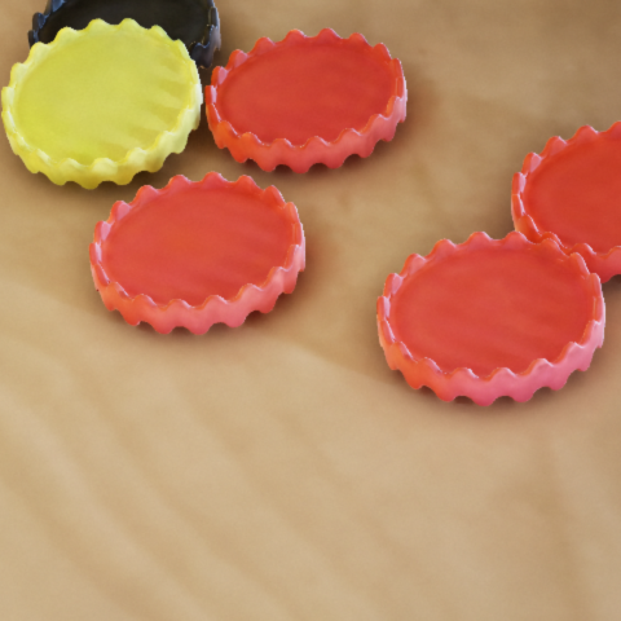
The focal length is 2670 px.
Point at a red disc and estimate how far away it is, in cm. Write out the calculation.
Location: (304, 102)
Edge pixels: (205, 105), (406, 97)
Span in pixels = √((406 − 205)² + (105 − 97)²) = 201 px
True span ≈ 3.2 cm
Distance = focal length × true span ÷ span in pixels = 2670 × 3.2 ÷ 201 = 42.5 cm
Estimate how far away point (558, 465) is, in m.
0.359
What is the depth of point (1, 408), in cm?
38.3
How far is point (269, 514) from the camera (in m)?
0.359
